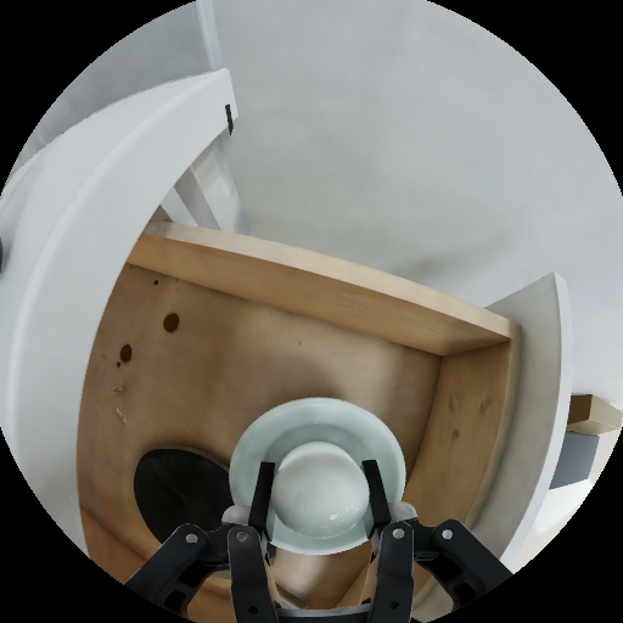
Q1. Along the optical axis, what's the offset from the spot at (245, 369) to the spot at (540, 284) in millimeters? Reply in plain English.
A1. My estimate is -92 millimetres.

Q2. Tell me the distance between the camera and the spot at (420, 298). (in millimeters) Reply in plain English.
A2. Looks like 109 millimetres.

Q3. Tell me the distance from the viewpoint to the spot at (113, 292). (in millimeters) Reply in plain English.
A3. I'd say 203 millimetres.

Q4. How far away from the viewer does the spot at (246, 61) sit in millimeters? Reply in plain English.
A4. Depth: 64 millimetres.

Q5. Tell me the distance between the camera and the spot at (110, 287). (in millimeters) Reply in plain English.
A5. The camera is 67 millimetres from the spot at (110, 287).

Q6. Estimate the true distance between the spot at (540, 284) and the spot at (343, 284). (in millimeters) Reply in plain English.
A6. That's roughly 132 millimetres.

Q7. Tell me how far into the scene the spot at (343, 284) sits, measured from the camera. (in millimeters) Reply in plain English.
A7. I'd estimate 115 millimetres.

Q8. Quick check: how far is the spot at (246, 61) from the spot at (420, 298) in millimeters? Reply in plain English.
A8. 161 millimetres or so.

